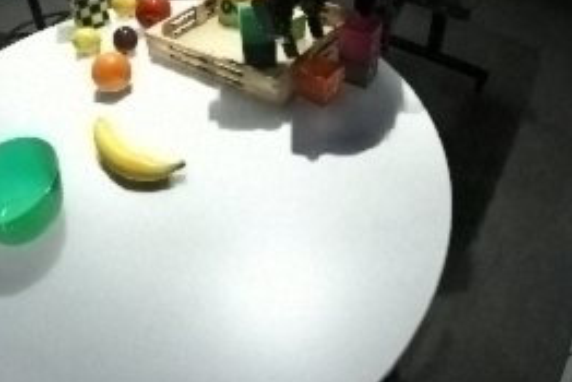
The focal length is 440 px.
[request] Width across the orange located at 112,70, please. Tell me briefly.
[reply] Something like 7.1 centimetres.
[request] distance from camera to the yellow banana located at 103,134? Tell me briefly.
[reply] Roughly 60.6 centimetres from the viewpoint.
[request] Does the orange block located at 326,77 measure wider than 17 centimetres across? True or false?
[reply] false
